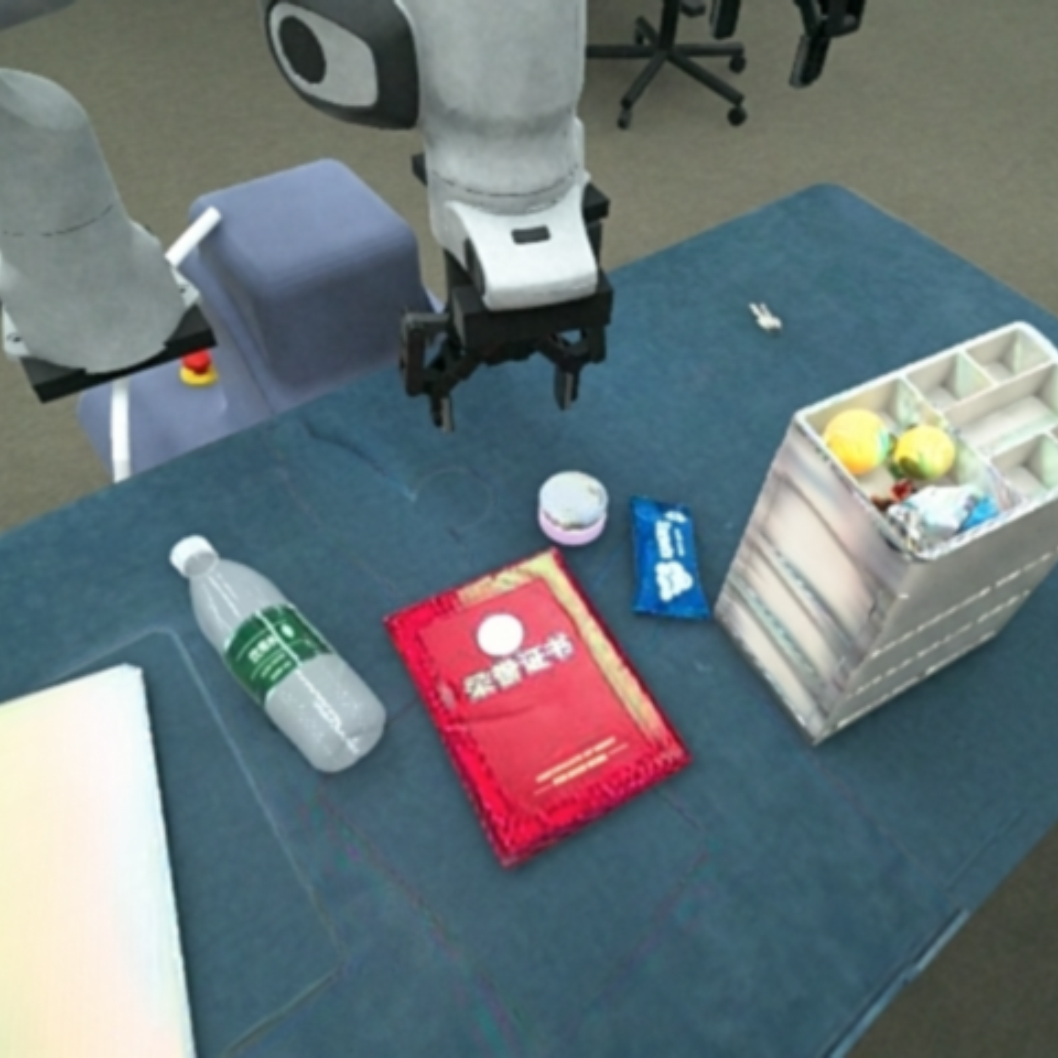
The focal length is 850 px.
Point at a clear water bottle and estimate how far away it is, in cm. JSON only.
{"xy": [344, 721], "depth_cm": 57.7}
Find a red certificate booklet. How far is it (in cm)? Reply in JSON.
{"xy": [508, 706], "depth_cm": 65.1}
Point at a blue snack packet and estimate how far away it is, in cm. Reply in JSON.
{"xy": [655, 547], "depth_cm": 74.1}
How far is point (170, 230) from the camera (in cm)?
215.0
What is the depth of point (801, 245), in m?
1.07
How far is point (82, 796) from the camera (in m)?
0.58
